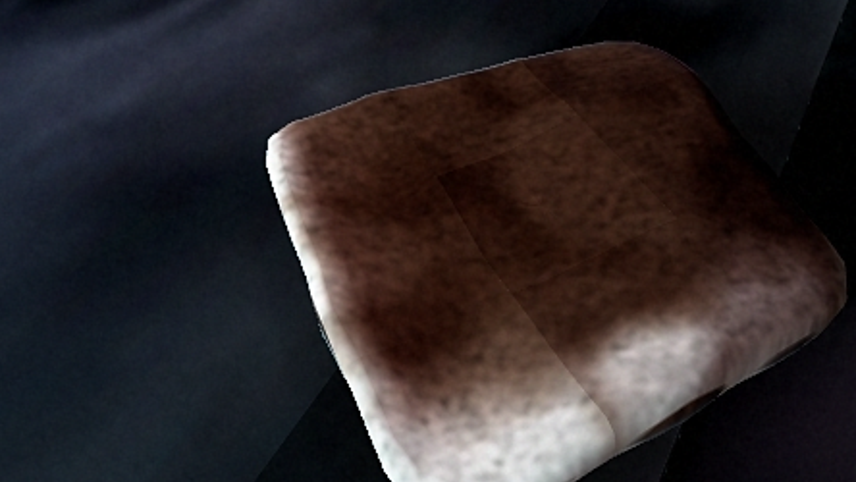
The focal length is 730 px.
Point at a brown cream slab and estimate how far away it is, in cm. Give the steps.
Position in the image: (587, 284)
Opposite edges: (331, 352), (761, 157)
Size in pixels = √((761 - 331)² + (352 - 157)²) = 472 px
Actual size ≈ 8.7 cm
Depth = focal length × actual size / size in pixels = 730 × 8.7 / 472 = 13.5 cm
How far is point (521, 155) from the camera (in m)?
0.15
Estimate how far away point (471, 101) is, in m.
0.16
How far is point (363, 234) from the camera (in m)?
0.13
